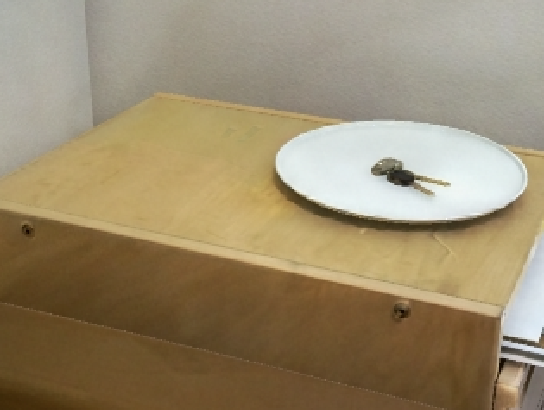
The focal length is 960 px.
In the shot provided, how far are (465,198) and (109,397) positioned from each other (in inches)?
16.55

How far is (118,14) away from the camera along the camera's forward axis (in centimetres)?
140.0

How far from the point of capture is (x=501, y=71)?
1.196 metres

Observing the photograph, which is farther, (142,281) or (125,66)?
(125,66)

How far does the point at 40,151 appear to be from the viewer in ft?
4.537

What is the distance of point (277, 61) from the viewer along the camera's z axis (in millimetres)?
1321

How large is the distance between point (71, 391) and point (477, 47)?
2.293ft

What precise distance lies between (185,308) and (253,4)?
54.9 centimetres

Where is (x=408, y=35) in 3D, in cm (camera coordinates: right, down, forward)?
(17.6, -21.8, 122.9)

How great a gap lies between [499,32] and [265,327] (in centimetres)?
53.1

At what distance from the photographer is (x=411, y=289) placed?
0.808m

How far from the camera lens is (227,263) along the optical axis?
0.861 meters

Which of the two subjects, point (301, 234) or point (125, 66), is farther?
point (125, 66)

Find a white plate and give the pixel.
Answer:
(477, 177)

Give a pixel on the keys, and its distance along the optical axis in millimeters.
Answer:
[394,177], 993 millimeters

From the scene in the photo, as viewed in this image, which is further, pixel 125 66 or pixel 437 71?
pixel 125 66

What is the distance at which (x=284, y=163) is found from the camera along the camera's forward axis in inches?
40.33

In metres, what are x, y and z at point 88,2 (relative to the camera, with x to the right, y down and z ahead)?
(-0.269, -0.297, 1.413)

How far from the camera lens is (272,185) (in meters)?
1.009
